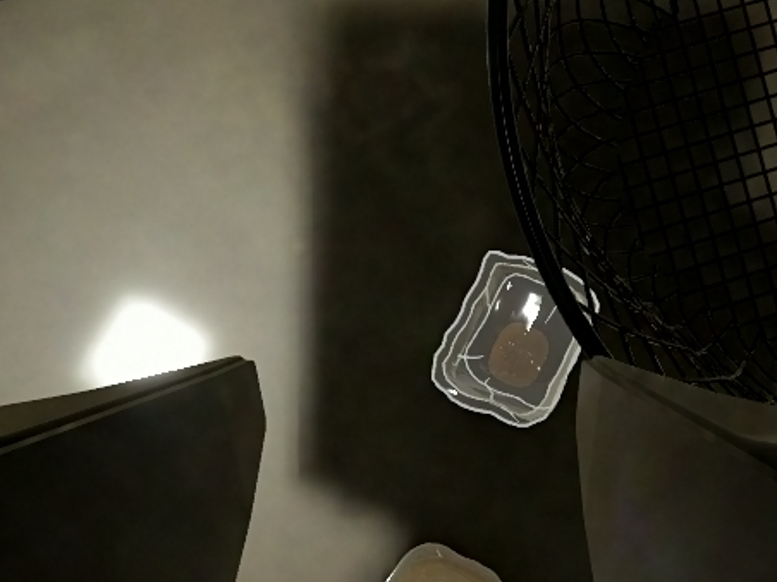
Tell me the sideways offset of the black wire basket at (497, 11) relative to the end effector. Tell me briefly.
That's 0.010 metres right.

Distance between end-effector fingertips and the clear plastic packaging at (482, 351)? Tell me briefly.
Roughly 0.131 metres.

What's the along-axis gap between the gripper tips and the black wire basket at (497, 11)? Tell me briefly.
0.064 metres along the approach axis.

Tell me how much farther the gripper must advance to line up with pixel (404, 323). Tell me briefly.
About 0.108 metres.

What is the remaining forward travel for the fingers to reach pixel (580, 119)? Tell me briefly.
I'd say 0.139 metres.

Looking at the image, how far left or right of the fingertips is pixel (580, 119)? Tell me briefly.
Estimate: 0.033 metres right.

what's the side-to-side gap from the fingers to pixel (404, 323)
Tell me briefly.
For pixel (404, 323): 0.010 metres left.

